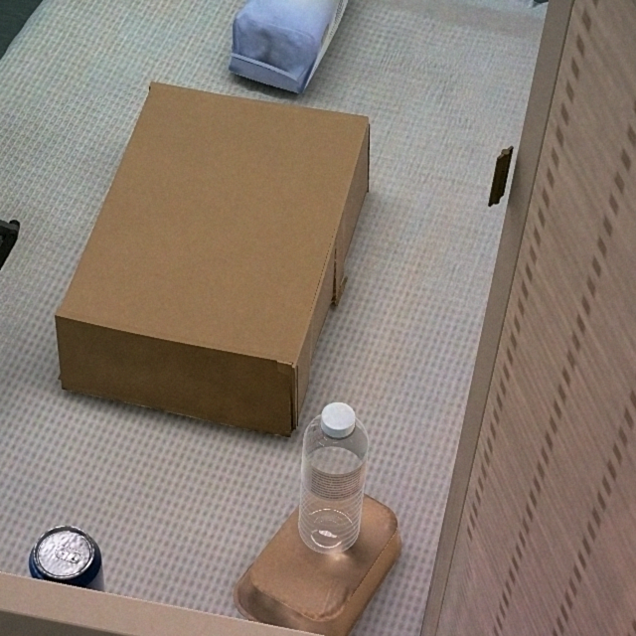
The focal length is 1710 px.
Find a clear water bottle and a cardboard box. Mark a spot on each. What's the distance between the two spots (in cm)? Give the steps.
Clear water bottle: at (332, 514), depth ≈ 159.2 cm
Cardboard box: at (180, 274), depth ≈ 177.2 cm
Gap in the image plane ≈ 27.6 cm
Depth gap = 177.2 - 159.2 = 18.0 cm
Total distance = sqrt(gap in the image plane^2 + depth gap^2) = sqrt(27.6^2 + 18.0^2) = 33.0 cm
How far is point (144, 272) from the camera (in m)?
1.77
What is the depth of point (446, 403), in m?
1.84
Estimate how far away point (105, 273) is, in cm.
176.9
